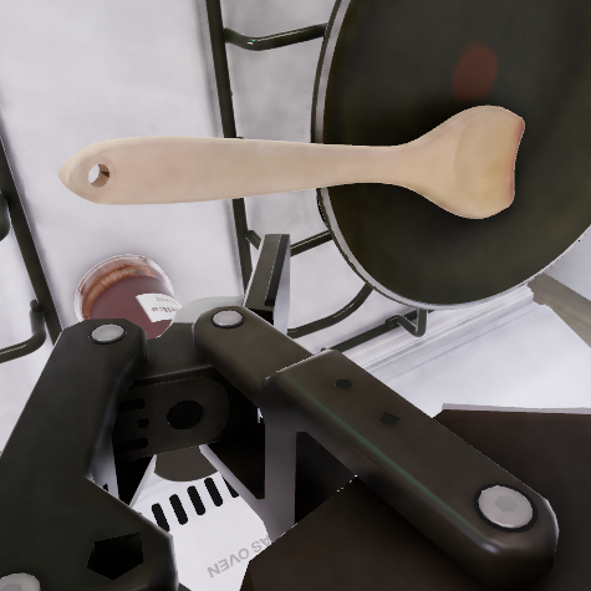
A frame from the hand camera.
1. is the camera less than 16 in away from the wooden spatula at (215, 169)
yes
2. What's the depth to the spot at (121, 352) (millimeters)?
It's about 107 mm away.
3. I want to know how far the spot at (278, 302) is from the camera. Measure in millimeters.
I'd estimate 131 mm.
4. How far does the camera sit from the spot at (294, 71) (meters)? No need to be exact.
Roughly 0.38 m from the viewpoint.
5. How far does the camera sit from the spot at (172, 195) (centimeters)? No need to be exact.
Depth: 23 cm.
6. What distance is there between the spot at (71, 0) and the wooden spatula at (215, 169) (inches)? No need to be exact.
Straight line: 4 in.
